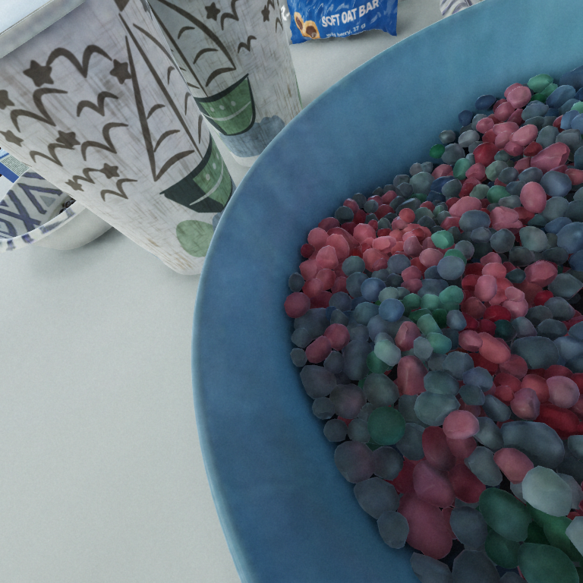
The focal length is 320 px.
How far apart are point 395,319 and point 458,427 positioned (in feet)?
0.087

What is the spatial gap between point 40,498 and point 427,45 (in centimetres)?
23.3

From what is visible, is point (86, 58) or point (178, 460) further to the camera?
point (178, 460)

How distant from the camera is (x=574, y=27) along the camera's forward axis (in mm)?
96

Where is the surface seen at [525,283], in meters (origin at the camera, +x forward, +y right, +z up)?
(0.082, 0.061, 0.002)

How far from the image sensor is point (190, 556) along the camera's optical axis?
0.345ft

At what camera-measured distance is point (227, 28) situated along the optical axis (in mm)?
154

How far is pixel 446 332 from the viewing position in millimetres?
75

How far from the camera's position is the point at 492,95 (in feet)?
0.359

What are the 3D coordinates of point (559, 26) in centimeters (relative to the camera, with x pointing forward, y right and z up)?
(9.7, 8.2, 8.1)

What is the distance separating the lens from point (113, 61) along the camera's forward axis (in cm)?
10.2

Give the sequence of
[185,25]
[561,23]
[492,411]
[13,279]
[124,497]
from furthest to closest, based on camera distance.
[13,279] → [185,25] → [124,497] → [561,23] → [492,411]

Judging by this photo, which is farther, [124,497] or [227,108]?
[227,108]

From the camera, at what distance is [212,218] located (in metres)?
0.158

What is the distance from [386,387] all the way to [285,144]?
0.253 feet

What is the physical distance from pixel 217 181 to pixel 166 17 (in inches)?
3.09

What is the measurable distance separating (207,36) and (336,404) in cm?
17.9

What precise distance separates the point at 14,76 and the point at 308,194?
92mm

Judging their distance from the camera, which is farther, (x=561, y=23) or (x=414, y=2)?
(x=414, y=2)

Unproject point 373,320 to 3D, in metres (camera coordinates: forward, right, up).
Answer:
(0.081, 0.021, -0.007)

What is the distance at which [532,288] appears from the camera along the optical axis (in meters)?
0.081

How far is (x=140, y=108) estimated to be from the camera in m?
0.113

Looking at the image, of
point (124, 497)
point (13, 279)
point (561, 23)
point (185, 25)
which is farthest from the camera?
point (13, 279)
